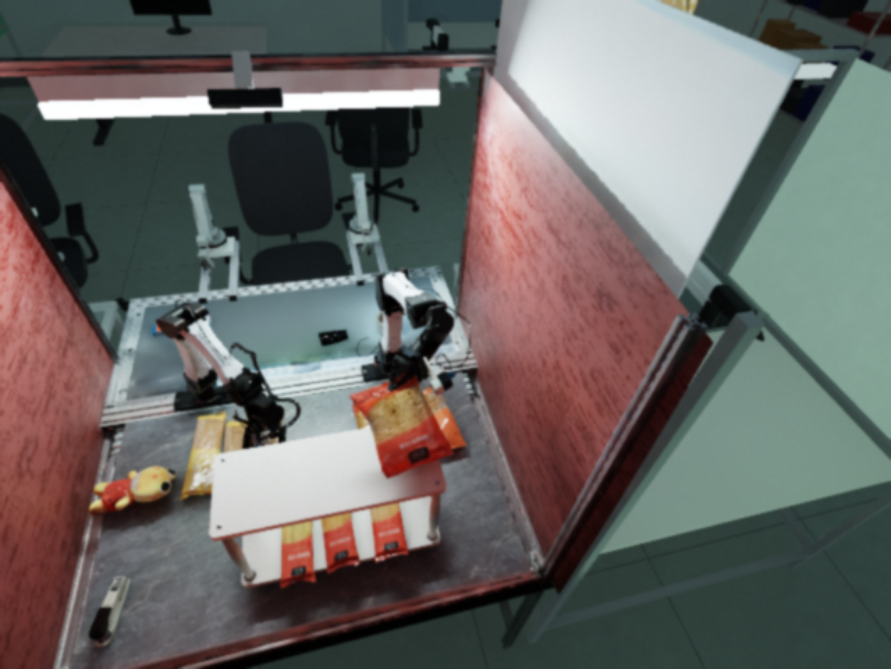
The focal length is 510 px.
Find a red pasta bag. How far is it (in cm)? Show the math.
Location: (401, 413)
Endpoints: (384, 383), (419, 465)
Span in pixels = √((419 - 384)² + (465 - 383)²) = 89 px
True span ≈ 20.9 cm
Distance from the camera = focal length × true span / span in pixels = 510 × 20.9 / 89 = 119.8 cm
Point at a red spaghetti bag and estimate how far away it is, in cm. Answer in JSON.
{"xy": [337, 530], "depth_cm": 131.1}
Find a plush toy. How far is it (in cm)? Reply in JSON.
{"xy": [124, 495], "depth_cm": 137.3}
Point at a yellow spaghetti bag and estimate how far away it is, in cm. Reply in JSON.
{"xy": [213, 434], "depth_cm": 156.9}
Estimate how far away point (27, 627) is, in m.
1.121
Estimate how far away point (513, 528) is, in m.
1.442
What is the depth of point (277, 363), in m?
1.803
